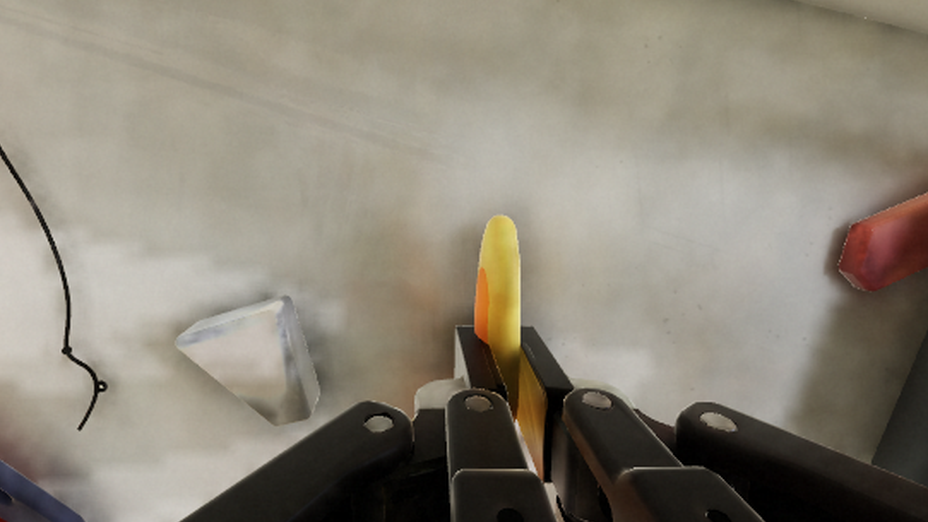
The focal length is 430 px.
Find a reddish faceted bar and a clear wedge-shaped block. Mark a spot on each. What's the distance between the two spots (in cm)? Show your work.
Reddish faceted bar: at (891, 255), depth ~ 11.9 cm
Clear wedge-shaped block: at (242, 360), depth ~ 11.5 cm
Offset in the image plane ~ 18.1 cm
Depth offset = 11.9 - 11.5 = 0.4 cm
Total distance = sqrt(offset in the image plane**2 + depth offset**2) = sqrt(18.1**2 + 0.4**2) = 18.1 cm
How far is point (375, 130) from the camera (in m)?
0.121
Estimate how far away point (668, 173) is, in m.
0.122
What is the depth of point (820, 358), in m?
0.132
